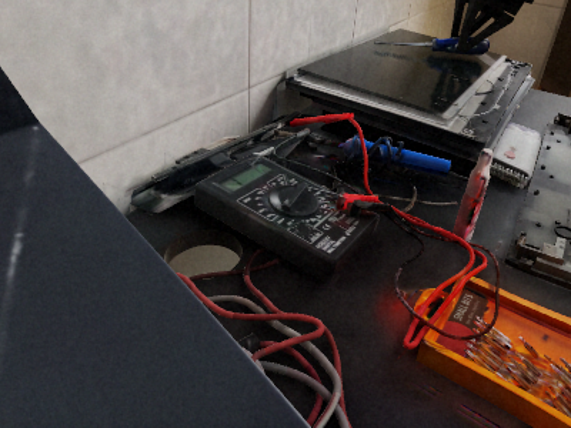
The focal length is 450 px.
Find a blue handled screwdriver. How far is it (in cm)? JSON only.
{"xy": [450, 43], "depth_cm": 65.5}
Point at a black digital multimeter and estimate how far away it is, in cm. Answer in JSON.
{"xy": [281, 203], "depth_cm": 34.1}
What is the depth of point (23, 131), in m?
0.171
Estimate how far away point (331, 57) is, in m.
0.590
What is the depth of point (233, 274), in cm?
31.8
